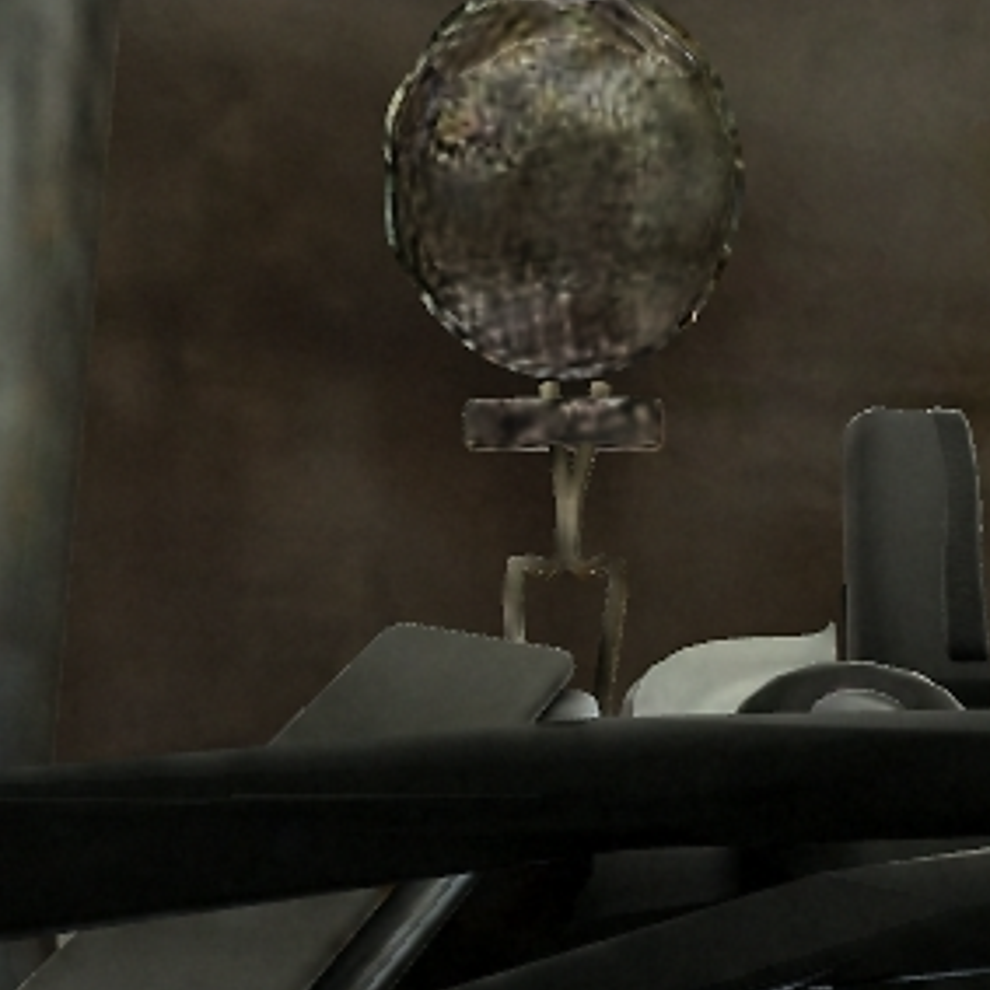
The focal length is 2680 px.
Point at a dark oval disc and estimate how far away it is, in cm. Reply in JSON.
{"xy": [631, 173], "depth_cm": 26.9}
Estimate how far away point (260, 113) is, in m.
0.315
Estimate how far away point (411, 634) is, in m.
0.123
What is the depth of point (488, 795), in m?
0.064
